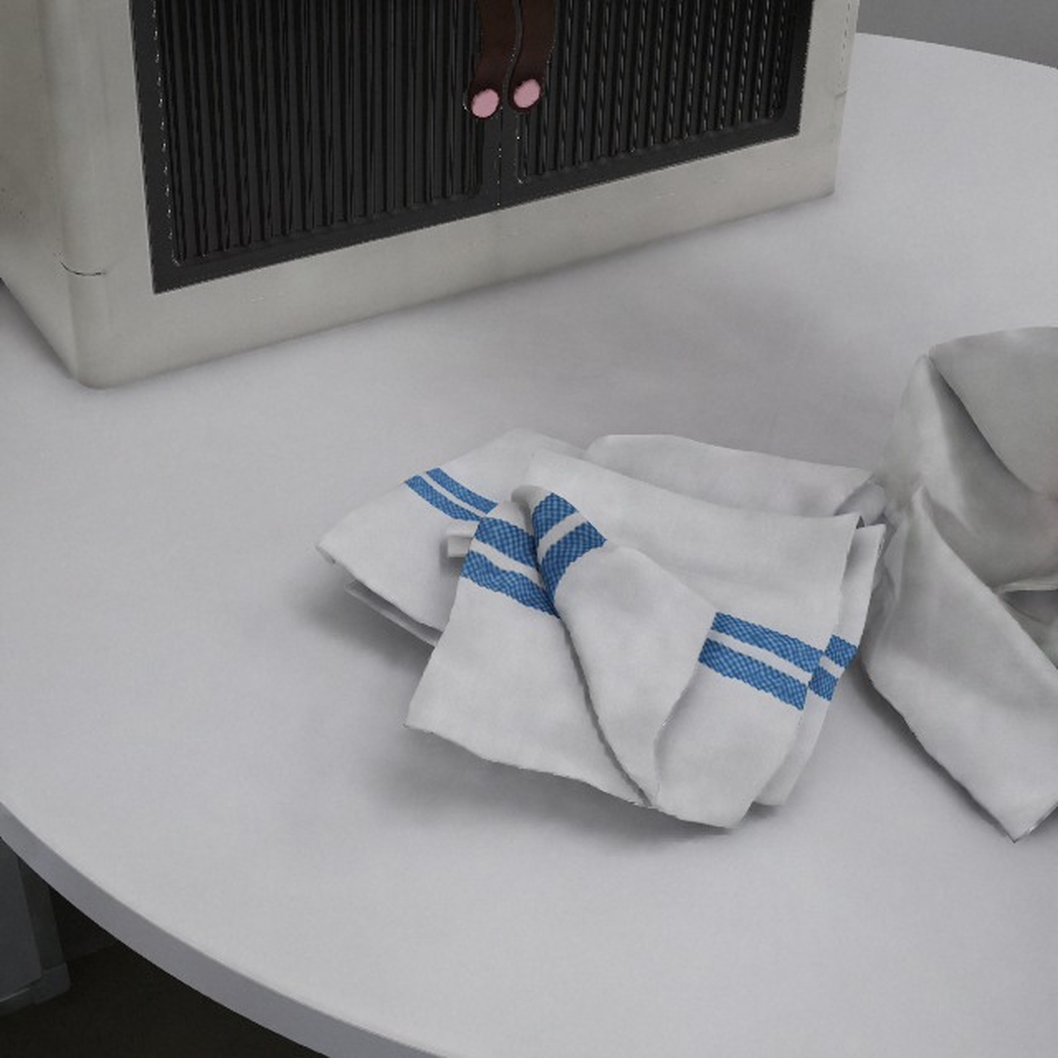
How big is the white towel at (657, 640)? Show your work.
Actual size: about 15.1 cm
Edge pixels: (456, 597), (837, 680)
Size in the image = sqrt((837 - 456)^2 + (680 - 597)^2) = 390 px
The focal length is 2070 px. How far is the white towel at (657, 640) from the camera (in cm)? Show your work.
Distance from the camera = focal length * actual size / size in the image = 2070 * 15.1 / 390 = 80.1 cm
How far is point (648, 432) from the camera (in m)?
1.016
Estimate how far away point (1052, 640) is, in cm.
84.8
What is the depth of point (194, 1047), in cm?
162.4
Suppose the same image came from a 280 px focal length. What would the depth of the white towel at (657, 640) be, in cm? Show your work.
Distance from the camera = focal length * actual size / size in the image = 280 * 15.1 / 390 = 10.8 cm
